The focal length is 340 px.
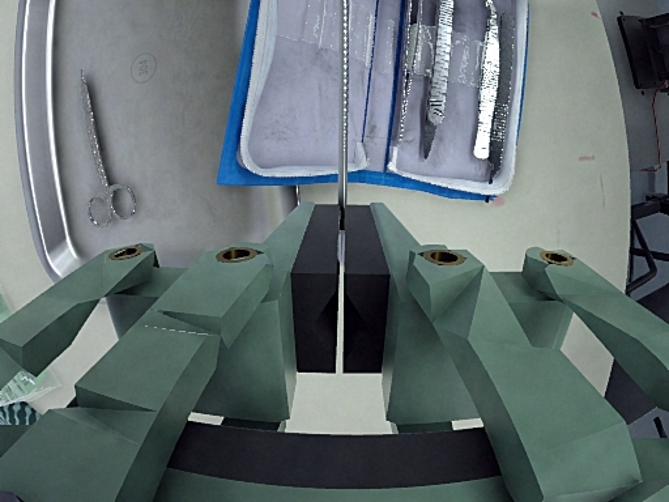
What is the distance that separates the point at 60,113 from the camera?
7.08 inches

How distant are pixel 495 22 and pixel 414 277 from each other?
19.8 cm

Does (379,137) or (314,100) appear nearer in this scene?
(314,100)

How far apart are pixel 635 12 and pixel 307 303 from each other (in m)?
0.95

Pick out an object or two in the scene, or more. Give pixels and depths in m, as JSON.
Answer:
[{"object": "scissors", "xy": [106, 195], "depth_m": 0.194}, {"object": "scalpel handle", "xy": [507, 24], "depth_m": 0.158}, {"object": "curved tweezers", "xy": [485, 94], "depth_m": 0.171}]

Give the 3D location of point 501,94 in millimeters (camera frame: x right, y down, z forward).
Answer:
(100, -94, 173)

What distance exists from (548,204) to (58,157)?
35.3 cm

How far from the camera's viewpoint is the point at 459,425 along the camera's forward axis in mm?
260

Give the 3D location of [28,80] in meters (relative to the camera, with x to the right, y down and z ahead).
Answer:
(-0.223, -0.124, 0.154)

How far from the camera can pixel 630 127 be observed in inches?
19.92

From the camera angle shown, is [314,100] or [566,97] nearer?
[314,100]

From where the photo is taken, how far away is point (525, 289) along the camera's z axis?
0.151 feet

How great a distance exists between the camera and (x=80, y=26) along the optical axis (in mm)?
159

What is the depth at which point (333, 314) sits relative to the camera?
7.5cm

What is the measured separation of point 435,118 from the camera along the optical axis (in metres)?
0.17

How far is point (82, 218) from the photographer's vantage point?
20.5 centimetres

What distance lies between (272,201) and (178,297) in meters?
0.15

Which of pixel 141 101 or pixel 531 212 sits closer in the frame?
pixel 141 101
